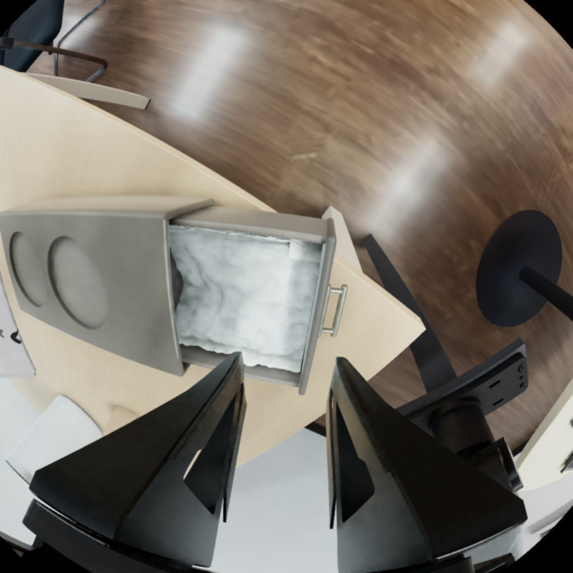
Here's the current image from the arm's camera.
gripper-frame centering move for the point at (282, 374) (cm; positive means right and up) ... -0.6, -6.6
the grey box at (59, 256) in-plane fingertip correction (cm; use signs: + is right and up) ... -18.6, +2.4
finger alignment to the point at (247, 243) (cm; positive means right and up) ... -2.8, +2.4
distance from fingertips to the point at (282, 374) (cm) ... 9.0
